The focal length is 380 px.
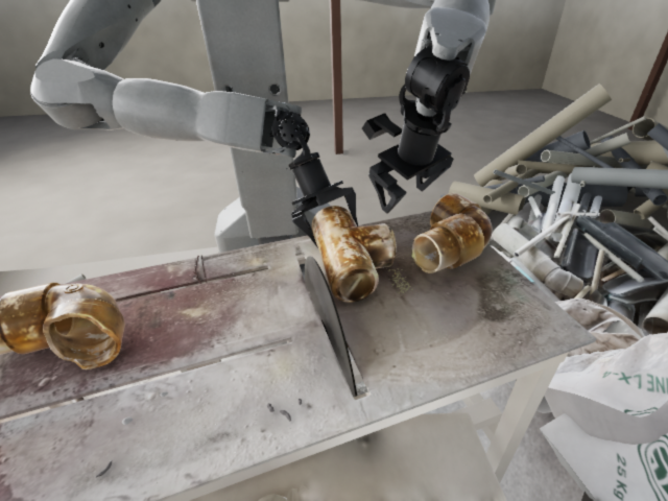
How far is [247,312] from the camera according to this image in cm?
64.3

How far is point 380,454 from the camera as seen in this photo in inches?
21.66

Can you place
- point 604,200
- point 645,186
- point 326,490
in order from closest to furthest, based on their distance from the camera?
point 326,490 < point 645,186 < point 604,200

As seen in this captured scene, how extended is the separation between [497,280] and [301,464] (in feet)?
1.49

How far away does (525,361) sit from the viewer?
0.54 metres

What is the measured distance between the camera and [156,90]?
2.281 feet

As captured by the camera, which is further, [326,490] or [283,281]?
[283,281]

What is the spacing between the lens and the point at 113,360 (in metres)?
0.57

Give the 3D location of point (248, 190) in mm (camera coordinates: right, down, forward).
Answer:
(-267, -191, 1227)

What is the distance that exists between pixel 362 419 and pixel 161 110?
2.013 ft

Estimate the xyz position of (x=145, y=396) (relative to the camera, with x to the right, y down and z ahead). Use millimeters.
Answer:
(-250, 195, 524)

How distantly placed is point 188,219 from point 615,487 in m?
2.23

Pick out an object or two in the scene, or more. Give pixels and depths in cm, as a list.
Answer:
- brown elbow fitting (446, 248): 65.3 cm
- stained pipe elbow (79, 333): 59.8 cm
- stained pvc tee fitting (362, 253): 63.4 cm

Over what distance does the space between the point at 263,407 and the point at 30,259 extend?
209.2 cm

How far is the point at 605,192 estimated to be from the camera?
1990 millimetres

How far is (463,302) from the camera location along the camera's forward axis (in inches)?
25.27

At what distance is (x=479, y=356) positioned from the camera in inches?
21.57

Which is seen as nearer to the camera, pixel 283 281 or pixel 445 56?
pixel 445 56
